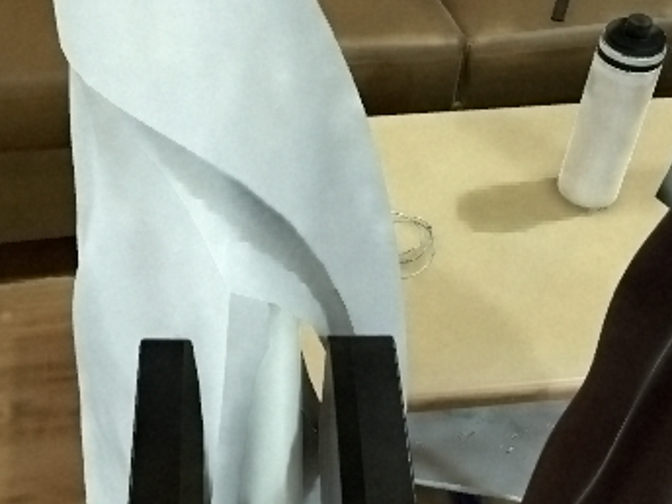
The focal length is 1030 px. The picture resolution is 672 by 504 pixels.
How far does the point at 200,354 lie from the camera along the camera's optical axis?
11.2 cm

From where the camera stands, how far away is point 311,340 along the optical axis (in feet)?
3.895

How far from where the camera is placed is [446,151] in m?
1.446

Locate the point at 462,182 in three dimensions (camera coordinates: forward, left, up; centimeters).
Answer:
(140.1, -16.7, 9.4)

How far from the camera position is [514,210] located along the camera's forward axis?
4.497 ft

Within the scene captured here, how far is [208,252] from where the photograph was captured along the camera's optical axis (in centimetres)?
11.4

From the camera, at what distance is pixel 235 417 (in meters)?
0.108

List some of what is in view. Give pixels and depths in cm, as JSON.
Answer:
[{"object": "white water bottle", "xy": [610, 122], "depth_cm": 128.0}]

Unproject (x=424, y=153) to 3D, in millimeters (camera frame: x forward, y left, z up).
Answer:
(1439, -121, 137)

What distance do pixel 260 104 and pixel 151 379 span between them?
0.032 meters

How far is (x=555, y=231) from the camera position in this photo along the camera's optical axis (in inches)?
53.07

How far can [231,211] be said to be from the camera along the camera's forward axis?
112mm
